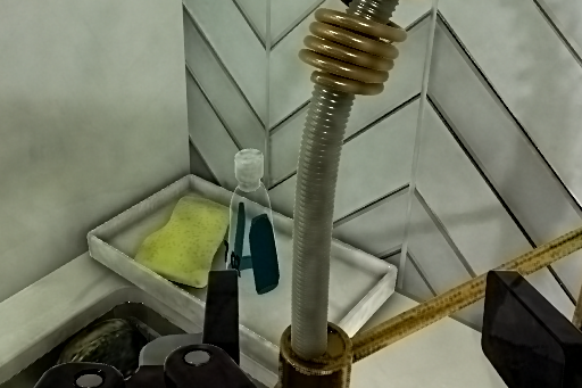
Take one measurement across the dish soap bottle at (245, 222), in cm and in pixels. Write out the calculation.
Physical span ≈ 3.7 cm
Endpoints: (229, 225), (272, 219)
Span in pixels = √((272 − 229)² + (225 − 219)²) = 43 px
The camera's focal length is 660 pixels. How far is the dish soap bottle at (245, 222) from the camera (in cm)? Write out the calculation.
Depth = focal length × physical span / span in pixels = 660 × 3.7 / 43 = 56.8 cm
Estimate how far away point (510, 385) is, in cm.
14.3
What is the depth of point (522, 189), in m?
0.473
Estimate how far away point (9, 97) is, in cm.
52.7
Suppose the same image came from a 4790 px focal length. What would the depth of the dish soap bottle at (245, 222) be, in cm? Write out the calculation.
Depth = focal length × physical span / span in pixels = 4790 × 3.7 / 43 = 412.2 cm
